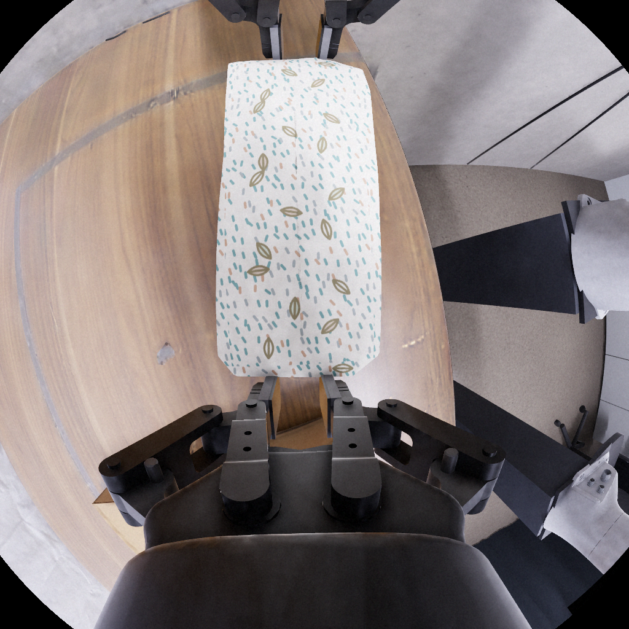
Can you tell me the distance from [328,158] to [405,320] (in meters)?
0.15

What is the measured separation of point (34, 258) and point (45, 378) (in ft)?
0.49

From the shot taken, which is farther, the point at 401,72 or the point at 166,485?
the point at 401,72

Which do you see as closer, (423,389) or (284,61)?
(284,61)

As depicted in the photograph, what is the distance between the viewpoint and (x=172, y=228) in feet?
0.70

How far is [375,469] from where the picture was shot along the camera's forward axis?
5.9 centimetres

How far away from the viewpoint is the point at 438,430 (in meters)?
0.09

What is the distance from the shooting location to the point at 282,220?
0.453ft

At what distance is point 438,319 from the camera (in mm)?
237

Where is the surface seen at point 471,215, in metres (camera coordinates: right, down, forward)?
(0.760, -0.477, 1.113)

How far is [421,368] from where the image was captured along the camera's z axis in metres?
0.24

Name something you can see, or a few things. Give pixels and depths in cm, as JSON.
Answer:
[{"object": "white patterned slab", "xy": [284, 266], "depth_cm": 14.0}]

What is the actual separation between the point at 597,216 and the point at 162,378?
1.790ft

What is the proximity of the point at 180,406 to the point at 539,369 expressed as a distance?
70.57 inches

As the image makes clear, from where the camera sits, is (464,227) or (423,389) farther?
(464,227)

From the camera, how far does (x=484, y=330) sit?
1166 millimetres

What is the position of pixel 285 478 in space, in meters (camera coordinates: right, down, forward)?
(-0.008, 0.046, 0.067)

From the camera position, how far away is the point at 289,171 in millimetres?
135
